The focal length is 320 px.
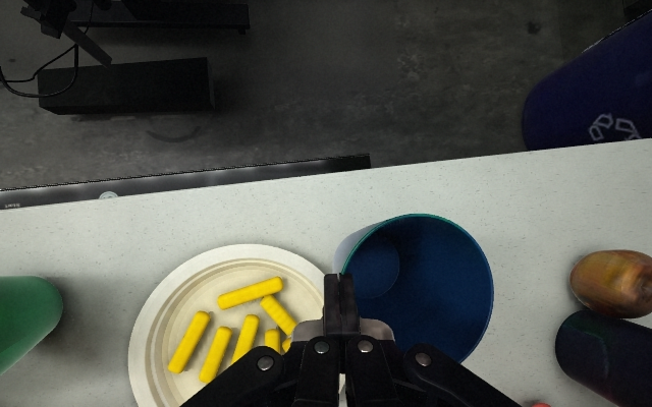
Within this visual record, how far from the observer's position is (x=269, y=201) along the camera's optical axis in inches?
10.98

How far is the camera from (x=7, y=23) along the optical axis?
1.03 meters

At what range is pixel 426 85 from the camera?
1.24 meters

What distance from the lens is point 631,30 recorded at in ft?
3.00

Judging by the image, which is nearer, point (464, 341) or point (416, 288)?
point (464, 341)

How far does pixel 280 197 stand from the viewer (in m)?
0.28

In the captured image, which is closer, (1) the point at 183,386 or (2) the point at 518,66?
(1) the point at 183,386

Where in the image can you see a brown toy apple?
(622, 295)

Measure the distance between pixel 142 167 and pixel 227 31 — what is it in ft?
1.85

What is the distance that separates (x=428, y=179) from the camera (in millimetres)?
302

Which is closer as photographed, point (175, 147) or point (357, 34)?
point (175, 147)

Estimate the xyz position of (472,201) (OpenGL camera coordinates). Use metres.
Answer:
(0.142, 0.001, -0.308)

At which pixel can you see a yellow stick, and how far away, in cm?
(279, 317), 26.6 cm

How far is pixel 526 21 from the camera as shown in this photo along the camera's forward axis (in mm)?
1317

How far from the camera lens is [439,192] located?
0.996 feet

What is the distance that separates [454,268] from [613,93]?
1104mm

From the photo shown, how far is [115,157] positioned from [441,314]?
1.20m

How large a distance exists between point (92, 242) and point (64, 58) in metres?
1.16

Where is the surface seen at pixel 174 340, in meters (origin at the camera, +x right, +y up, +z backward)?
(-0.125, -0.113, -0.263)
